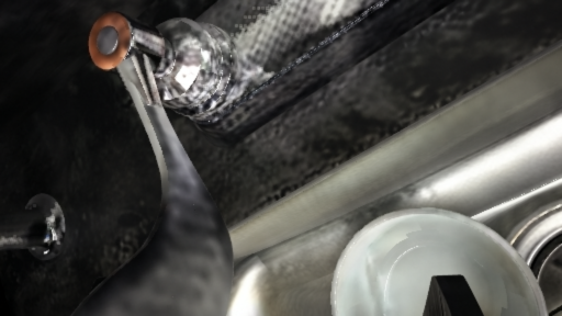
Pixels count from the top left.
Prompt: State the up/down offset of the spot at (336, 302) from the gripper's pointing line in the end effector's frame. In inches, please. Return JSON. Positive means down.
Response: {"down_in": 5.2}

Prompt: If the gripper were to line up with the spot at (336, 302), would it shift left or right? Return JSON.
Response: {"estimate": "right"}

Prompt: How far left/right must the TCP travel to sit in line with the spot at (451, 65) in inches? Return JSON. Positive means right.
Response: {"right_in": 2.4}

